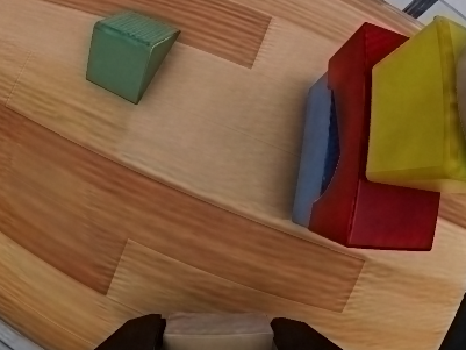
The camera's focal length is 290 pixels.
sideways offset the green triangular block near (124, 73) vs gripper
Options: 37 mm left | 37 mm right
37 mm left
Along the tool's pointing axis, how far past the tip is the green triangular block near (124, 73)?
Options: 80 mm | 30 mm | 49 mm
30 mm
